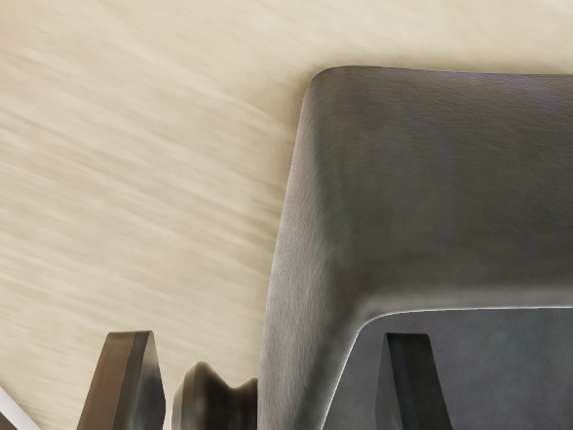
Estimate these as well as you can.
1. does the spot at (512, 138) sit further than 23 centimeters away from the lens
Return a boolean.
False
2. At what distance from the camera does the spot at (311, 386) appear (cm)?
7.9 centimeters.
3. distance from camera to the spot at (156, 252) (cm)?
15.1 centimeters.
4. Depth reading at the spot at (560, 180) (cm)?
8.6 centimeters.
